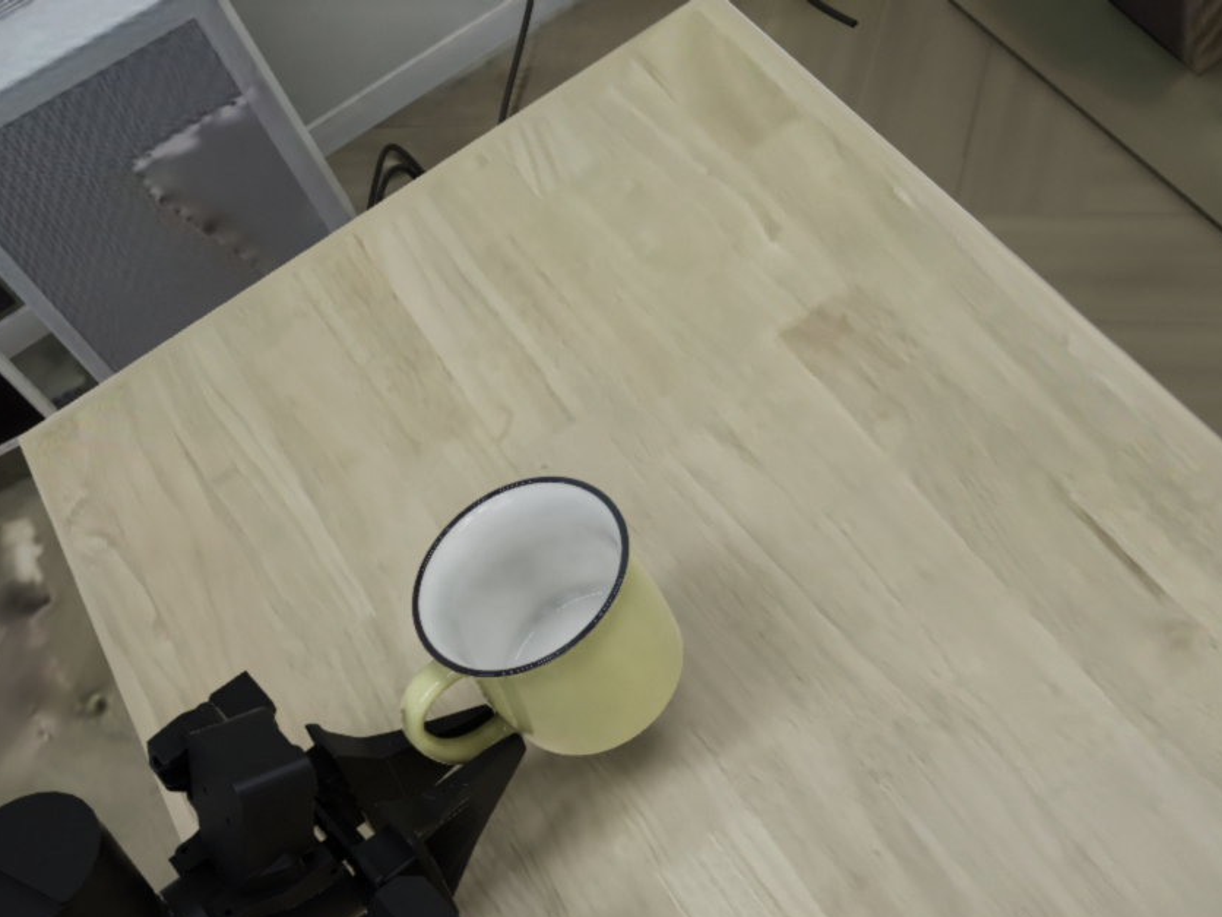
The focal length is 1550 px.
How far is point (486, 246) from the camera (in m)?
0.906
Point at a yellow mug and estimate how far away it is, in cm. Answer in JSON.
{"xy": [483, 601], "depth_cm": 67.7}
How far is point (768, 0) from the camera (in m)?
1.966
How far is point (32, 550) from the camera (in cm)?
187.6
